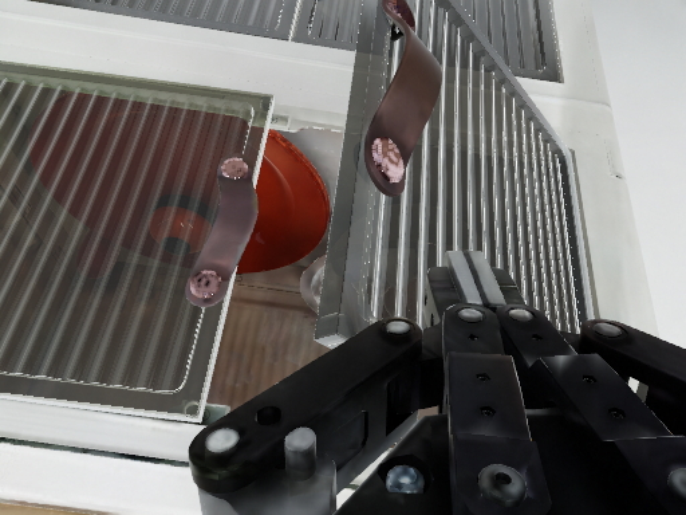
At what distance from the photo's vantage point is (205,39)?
1.207 ft

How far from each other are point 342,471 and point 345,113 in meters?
0.274

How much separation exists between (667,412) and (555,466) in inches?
1.49

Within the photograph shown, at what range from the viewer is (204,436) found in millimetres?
91

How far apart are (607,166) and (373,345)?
291mm

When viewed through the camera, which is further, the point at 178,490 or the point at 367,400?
the point at 178,490

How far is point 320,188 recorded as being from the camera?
43.5 cm

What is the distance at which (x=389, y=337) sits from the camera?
4.61 inches

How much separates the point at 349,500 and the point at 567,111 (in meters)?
0.350

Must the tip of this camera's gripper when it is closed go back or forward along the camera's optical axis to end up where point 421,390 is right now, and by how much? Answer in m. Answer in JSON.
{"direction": "back", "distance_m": 0.050}

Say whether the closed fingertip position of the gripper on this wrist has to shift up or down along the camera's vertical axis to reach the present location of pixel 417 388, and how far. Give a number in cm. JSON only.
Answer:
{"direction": "down", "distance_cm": 2.2}

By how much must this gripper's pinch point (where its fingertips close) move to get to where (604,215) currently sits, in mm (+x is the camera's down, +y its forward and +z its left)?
(-33, 152, -121)

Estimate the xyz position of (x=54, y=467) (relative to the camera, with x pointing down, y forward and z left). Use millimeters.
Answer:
(88, 227, 122)

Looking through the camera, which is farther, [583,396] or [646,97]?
[646,97]

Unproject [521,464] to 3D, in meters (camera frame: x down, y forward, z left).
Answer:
(0.029, 0.075, -0.025)

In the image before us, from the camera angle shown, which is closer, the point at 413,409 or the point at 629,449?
the point at 629,449

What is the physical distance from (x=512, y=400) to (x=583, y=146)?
306 mm

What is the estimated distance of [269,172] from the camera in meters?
0.461

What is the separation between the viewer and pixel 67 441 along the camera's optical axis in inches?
9.15

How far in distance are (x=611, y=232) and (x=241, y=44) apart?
26.8cm

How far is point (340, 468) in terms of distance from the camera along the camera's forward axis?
108mm

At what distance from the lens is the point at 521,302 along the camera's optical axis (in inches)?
5.58

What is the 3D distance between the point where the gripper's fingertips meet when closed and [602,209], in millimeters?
199

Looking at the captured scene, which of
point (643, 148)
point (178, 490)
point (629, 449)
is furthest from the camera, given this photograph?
point (643, 148)

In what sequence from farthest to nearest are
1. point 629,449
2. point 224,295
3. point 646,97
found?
point 646,97
point 224,295
point 629,449

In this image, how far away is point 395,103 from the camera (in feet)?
0.571

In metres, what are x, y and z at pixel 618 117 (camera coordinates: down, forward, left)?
(-0.223, 0.855, -0.438)
